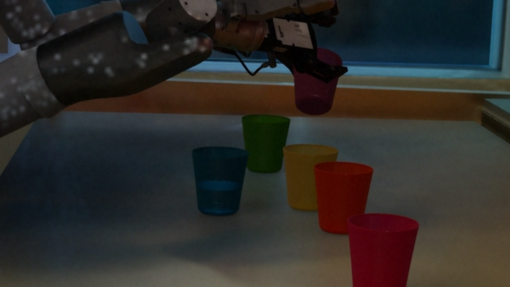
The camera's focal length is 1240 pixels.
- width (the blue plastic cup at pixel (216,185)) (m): 0.07
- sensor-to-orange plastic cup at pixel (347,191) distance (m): 1.61
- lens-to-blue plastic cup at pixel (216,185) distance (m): 1.68
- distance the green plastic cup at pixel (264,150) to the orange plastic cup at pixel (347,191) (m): 0.38
